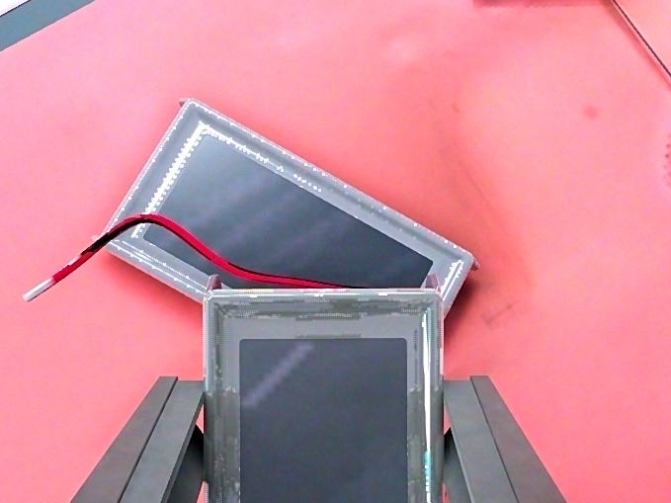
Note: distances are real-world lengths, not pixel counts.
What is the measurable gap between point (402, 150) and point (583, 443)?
0.121 meters

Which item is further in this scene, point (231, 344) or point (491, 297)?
point (491, 297)

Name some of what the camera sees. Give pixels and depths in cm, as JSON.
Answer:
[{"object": "red-black wire", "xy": [89, 251], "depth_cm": 18.7}]

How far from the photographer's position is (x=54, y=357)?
237mm

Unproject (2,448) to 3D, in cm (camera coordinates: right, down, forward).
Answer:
(-10.7, 6.3, 23.1)

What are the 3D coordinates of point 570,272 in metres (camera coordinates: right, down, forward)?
(0.085, 0.007, 0.258)

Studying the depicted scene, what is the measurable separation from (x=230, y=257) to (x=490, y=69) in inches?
4.76

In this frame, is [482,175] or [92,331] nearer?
[92,331]

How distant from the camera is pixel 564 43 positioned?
10.70 inches

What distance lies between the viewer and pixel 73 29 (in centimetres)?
25.5

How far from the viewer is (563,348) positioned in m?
0.253

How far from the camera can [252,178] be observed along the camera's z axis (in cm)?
23.8

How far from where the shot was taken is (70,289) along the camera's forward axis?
24.1cm

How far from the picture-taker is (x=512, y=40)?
0.270 m

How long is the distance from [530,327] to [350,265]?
2.76 inches

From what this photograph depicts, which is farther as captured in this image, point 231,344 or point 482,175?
point 482,175

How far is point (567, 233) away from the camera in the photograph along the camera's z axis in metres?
0.260

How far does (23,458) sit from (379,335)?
0.134 metres
